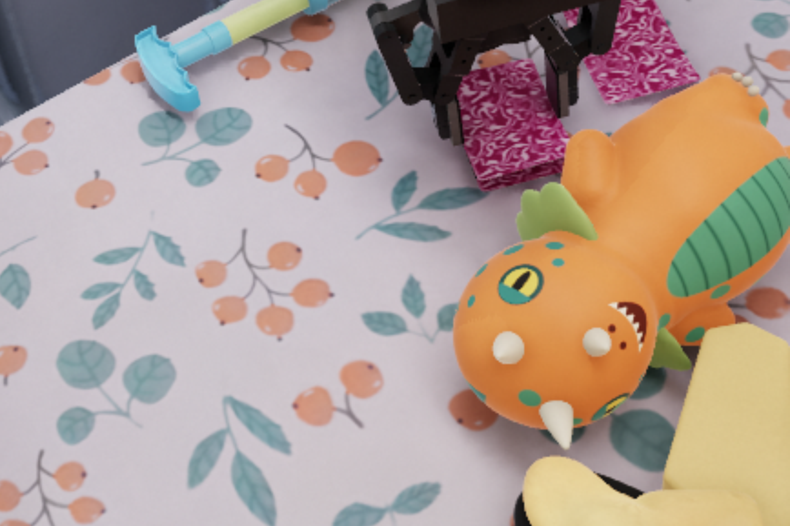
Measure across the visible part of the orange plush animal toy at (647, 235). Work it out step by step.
True size ≈ 20.8 cm
Edges: (496, 411), (764, 101)
Apparent size = √((764 − 496)² + (411 − 101)²) = 410 px
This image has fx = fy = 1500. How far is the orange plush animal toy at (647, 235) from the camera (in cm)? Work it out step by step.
Distance from the camera = focal length × true size ÷ apparent size = 1500 × 20.8 ÷ 410 = 76.1 cm
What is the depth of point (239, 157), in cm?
90.9
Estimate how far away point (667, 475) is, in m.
0.68
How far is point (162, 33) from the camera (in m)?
1.24
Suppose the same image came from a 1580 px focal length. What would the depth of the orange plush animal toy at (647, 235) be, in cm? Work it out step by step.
Distance from the camera = focal length × true size ÷ apparent size = 1580 × 20.8 ÷ 410 = 80.2 cm
